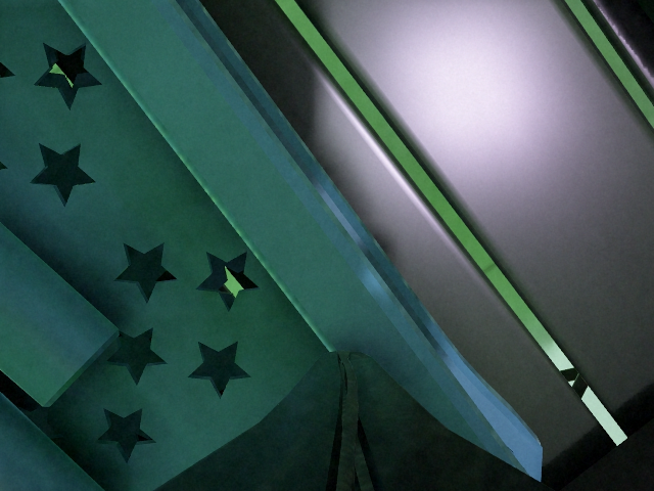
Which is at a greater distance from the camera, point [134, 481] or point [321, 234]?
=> point [134, 481]
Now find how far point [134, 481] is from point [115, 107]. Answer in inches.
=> 3.0
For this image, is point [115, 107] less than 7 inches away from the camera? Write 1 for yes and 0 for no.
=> 1
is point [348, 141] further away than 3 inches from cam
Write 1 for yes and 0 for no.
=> 1
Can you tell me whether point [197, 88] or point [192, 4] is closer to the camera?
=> point [197, 88]
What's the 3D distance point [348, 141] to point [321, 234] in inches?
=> 3.4
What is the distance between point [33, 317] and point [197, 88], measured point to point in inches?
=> 2.0
